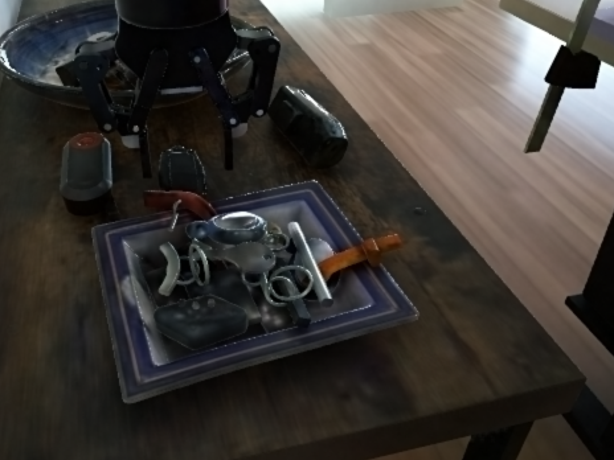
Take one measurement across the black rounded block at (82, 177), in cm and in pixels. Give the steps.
Real span ~ 3.8 cm
Edges: (60, 181), (111, 174)
Span in pixels = sqrt((111 - 60)**2 + (181 - 174)**2) = 51 px
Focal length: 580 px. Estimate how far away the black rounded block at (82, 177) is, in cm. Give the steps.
Depth = focal length * real span / span in pixels = 580 * 3.8 / 51 = 43.2 cm
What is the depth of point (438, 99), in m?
2.208
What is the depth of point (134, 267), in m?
0.367
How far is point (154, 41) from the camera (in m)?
0.382
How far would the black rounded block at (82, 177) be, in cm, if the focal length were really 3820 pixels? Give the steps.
Depth = focal length * real span / span in pixels = 3820 * 3.8 / 51 = 284.6 cm
